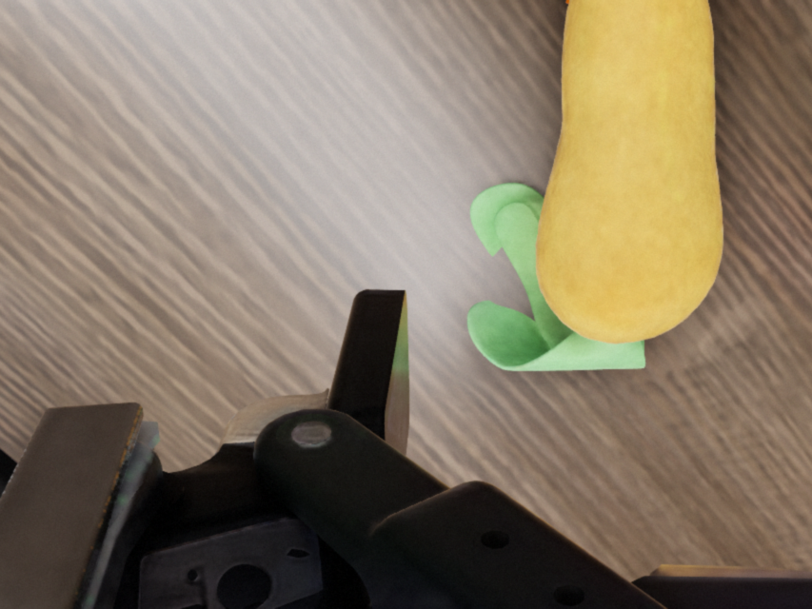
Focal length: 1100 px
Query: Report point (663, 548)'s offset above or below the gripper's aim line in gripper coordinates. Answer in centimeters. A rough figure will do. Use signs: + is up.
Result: -12
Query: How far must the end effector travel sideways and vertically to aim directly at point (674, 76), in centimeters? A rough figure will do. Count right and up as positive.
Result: (1, 2)
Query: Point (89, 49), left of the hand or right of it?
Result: left
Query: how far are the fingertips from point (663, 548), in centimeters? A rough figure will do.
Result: 15
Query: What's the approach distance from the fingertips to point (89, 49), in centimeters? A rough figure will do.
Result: 10
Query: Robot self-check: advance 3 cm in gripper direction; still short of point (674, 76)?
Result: Yes
